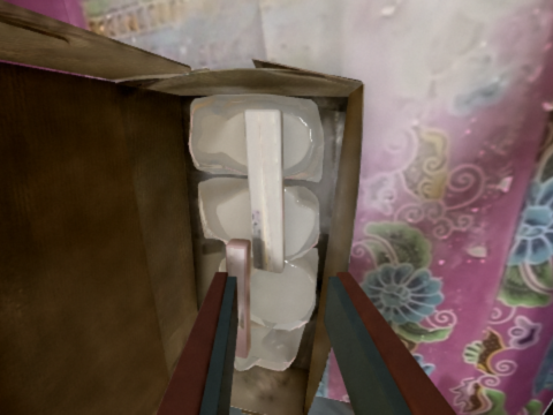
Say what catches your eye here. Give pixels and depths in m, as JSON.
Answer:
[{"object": "white bar", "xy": [269, 203], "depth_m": 0.135}]

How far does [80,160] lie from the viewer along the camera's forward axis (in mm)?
93

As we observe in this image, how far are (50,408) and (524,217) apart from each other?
0.820ft

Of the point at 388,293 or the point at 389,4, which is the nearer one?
the point at 389,4

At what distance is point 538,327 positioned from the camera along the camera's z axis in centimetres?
16.4

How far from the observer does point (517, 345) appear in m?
0.170

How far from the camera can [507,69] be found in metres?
0.122

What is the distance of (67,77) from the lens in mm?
85

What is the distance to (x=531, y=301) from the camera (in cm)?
15.9

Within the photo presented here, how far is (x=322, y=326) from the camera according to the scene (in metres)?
0.169

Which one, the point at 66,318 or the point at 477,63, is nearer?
the point at 66,318

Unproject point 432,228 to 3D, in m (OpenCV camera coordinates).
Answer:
(0.093, 0.013, 0.154)

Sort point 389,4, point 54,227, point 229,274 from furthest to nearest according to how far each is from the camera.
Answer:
point 229,274
point 389,4
point 54,227

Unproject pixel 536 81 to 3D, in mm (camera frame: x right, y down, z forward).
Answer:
(119, -58, 122)

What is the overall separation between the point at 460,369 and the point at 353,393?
18.3 centimetres

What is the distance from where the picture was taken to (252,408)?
17.8 cm

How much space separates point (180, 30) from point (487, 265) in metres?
0.232
